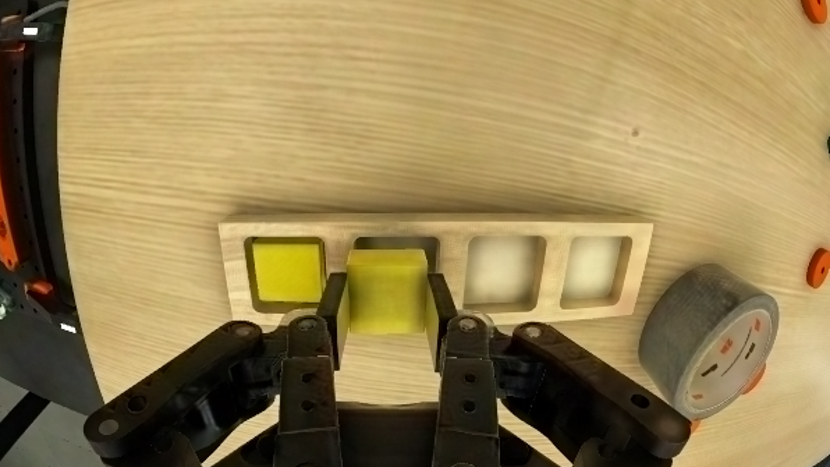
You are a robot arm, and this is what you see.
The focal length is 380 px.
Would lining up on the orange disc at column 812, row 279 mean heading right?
yep
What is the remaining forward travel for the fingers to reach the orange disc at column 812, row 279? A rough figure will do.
2 cm
